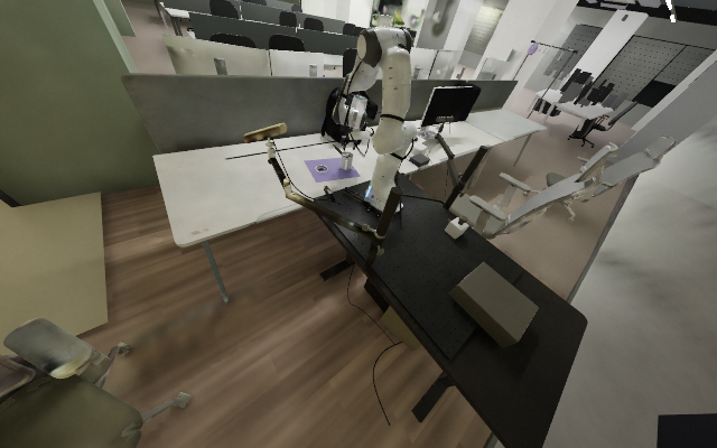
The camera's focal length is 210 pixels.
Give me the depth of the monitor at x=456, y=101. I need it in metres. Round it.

~2.0 m

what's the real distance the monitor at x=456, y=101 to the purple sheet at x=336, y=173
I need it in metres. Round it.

~1.4 m

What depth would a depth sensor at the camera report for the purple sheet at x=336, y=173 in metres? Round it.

~1.5 m

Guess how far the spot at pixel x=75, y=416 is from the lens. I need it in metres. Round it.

~0.7 m

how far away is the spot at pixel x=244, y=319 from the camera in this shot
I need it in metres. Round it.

~1.4 m

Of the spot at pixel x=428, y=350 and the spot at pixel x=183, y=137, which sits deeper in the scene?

the spot at pixel x=183, y=137

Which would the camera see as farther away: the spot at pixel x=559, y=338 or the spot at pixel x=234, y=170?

the spot at pixel x=234, y=170

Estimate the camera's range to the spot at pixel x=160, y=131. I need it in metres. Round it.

~1.2 m

